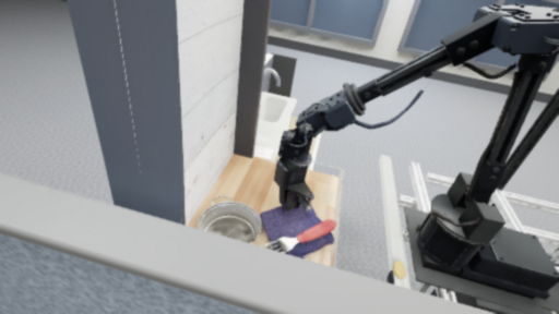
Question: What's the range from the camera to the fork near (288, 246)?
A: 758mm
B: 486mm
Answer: B

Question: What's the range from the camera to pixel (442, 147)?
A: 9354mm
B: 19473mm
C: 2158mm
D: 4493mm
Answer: C

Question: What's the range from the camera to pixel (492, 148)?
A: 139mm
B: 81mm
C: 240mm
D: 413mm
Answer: D

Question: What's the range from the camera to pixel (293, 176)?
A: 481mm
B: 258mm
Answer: A

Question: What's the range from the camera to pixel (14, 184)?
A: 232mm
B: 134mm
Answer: A

